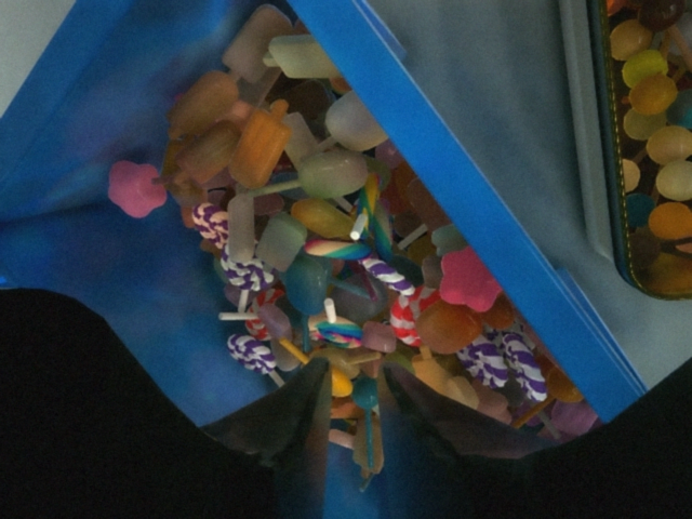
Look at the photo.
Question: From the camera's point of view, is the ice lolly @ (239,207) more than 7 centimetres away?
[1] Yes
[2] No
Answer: 1

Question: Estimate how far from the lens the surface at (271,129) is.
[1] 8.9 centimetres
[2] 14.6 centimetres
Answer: 2

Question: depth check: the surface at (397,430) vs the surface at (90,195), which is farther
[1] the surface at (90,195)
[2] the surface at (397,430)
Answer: 1

